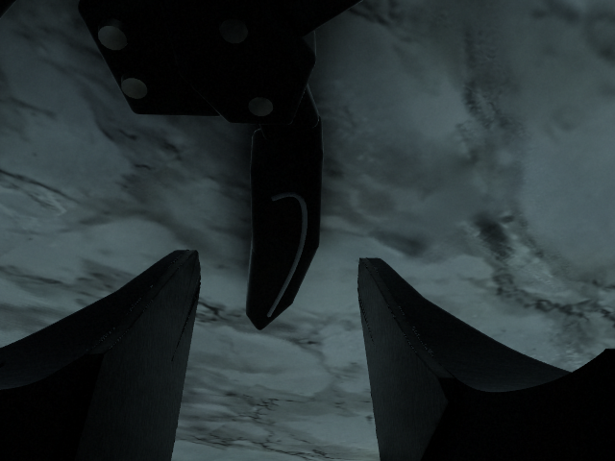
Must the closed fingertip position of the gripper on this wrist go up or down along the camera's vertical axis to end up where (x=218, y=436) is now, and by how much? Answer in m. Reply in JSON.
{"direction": "down", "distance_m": 0.119}

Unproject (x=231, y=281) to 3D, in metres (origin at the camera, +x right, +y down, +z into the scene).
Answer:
(-0.028, 0.019, 0.201)

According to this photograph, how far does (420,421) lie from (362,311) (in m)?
0.063

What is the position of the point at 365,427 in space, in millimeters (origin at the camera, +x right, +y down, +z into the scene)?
(34, 117, 331)

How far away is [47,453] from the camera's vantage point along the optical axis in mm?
70

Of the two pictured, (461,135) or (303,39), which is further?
(461,135)

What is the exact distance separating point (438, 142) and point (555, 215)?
5.3cm

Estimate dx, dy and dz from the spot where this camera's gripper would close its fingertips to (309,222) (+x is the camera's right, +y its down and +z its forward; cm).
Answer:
(1.0, -0.8, 0.2)

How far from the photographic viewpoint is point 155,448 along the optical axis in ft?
0.370

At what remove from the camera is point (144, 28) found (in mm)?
104

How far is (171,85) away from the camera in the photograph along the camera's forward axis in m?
0.115

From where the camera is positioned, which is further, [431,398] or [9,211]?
[9,211]

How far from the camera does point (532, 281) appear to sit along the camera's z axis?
0.205 meters

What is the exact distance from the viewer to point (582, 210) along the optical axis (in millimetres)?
172

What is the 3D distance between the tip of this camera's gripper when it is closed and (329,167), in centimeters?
3.1

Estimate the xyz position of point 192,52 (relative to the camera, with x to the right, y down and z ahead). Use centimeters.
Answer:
(-2.2, -3.4, 10.7)

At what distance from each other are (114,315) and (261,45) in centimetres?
5.7

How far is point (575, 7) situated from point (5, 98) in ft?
0.431

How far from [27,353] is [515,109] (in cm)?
12.0

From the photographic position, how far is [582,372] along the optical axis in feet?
0.130

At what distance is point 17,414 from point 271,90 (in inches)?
2.99

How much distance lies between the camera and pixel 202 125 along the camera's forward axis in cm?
14.2

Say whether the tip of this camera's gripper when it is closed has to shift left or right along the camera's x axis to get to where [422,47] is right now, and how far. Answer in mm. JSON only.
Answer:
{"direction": "right", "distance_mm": 35}

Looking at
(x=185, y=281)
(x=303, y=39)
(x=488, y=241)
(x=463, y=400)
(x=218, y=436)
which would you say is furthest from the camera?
(x=218, y=436)

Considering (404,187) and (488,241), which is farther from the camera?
(488,241)

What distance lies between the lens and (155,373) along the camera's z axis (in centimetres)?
11.1

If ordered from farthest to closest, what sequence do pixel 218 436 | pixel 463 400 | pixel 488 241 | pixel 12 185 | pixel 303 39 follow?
pixel 218 436 → pixel 488 241 → pixel 12 185 → pixel 303 39 → pixel 463 400
